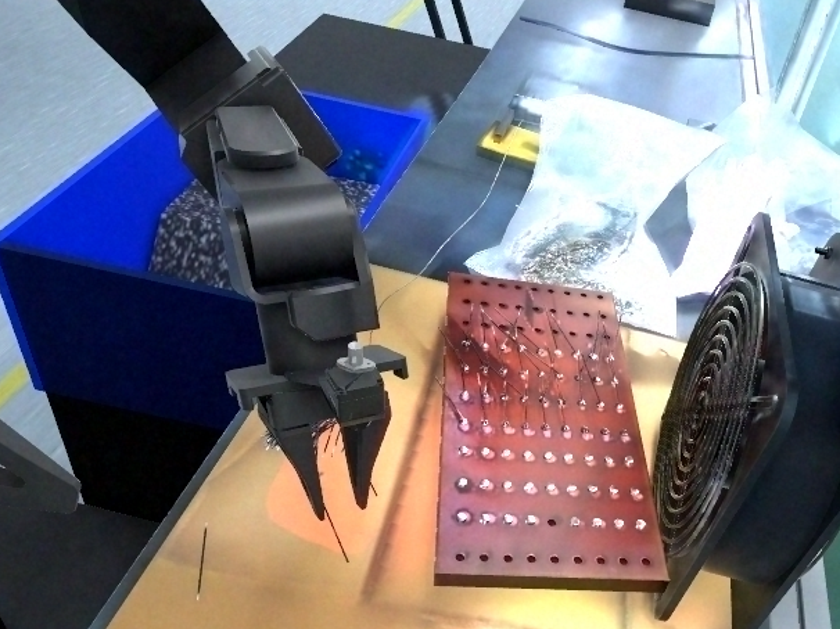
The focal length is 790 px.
Q1. How wide is the red perforated board at pixel <560, 416>?
a) 15 cm
b) 6 cm
c) 4 cm
d) 10 cm
A1. a) 15 cm

Q2. Find the distance between the red perforated board at pixel <560, 416> and the camera.
a) 28 cm
b) 59 cm
A2. b) 59 cm

Q3. In three-dimensional space, how far apart are the clear plastic bag at pixel <570, 244> and the red perforated board at pixel <560, 416>?
a) 29 cm
b) 46 cm
A3. a) 29 cm

Q4. Report the depth value at the clear plastic bag at pixel <570, 244>.
a) 82 cm
b) 175 cm
A4. a) 82 cm

